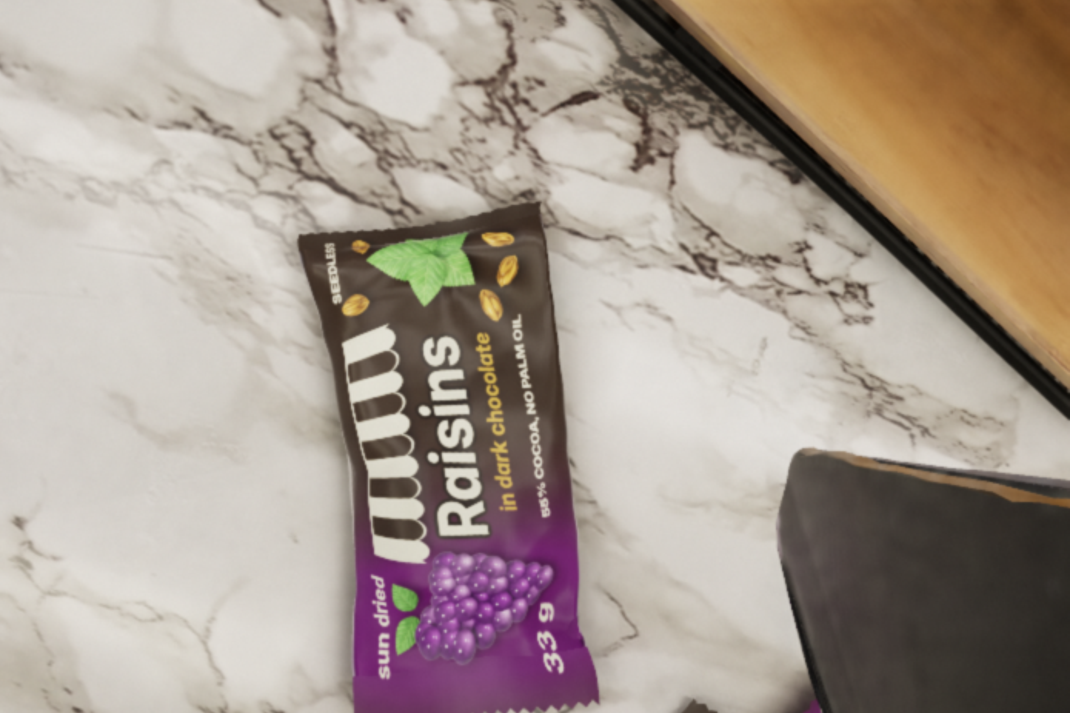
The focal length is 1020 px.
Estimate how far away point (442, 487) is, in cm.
24.6
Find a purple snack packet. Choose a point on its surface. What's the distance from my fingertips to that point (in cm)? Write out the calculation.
Where the fingertips would meet: pixel (362, 418), depth ≈ 8.9 cm
Purple snack packet: pixel (476, 550), depth ≈ 24.8 cm
Forward = object depth - fingertip depth = 24.8 - 8.9 = 15.9 cm
Right of the fingertips ≈ 1.0 cm
Down from the fingertips ≈ 4.0 cm
Straight-line distance = √(forward² + right² + down²) = √(15.9² + 1.0² + 4.0²) = 16.4 cm
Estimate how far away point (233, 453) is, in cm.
25.7
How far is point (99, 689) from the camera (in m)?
0.256
